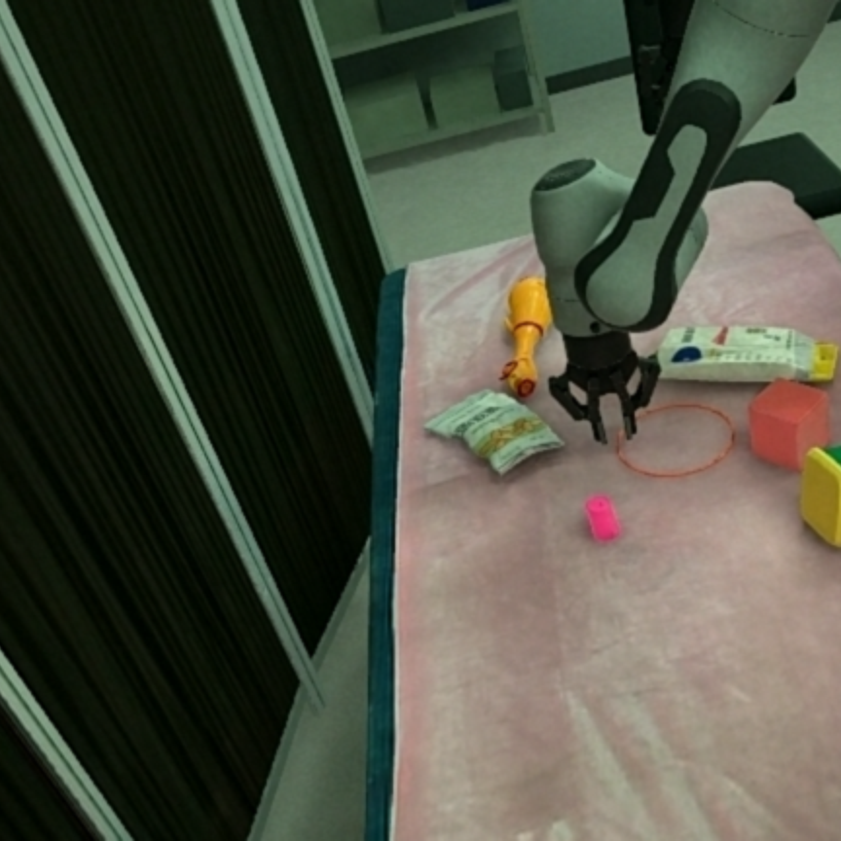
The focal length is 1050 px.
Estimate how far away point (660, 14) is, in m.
1.270
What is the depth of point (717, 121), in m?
0.887
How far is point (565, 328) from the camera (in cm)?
115.4
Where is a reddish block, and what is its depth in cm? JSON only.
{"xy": [799, 413], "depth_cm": 116.8}
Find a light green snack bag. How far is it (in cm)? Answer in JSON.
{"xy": [507, 423], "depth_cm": 136.5}
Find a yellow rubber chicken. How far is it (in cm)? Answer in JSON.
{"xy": [530, 329], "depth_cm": 154.2}
